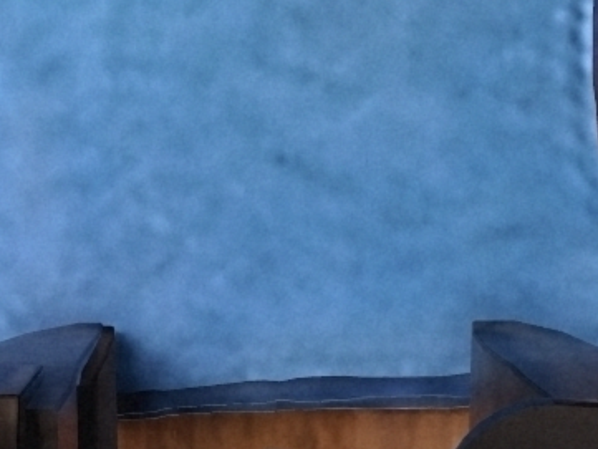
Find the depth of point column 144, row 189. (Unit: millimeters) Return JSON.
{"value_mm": 170}
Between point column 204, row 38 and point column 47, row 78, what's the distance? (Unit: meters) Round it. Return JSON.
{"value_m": 0.02}
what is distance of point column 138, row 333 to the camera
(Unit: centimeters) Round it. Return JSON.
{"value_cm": 17}
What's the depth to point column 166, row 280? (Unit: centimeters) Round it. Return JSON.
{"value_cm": 17}
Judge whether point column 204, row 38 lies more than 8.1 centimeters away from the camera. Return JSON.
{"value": true}
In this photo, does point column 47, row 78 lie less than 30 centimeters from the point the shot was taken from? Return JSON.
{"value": true}
